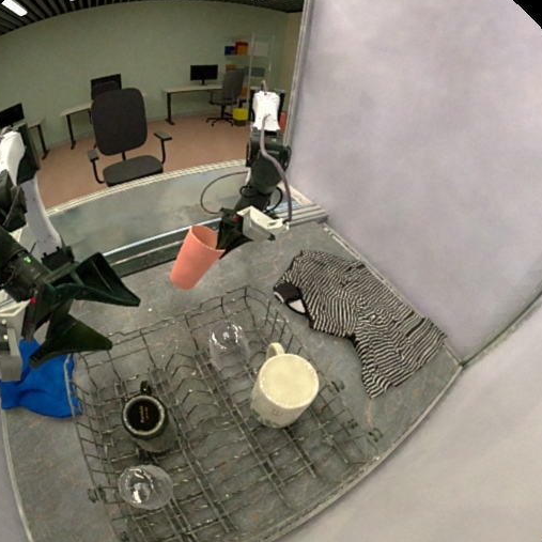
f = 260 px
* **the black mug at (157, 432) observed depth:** 30.9 cm
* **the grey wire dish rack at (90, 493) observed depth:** 23.3 cm
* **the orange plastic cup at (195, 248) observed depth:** 50.4 cm
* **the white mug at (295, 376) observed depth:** 40.9 cm
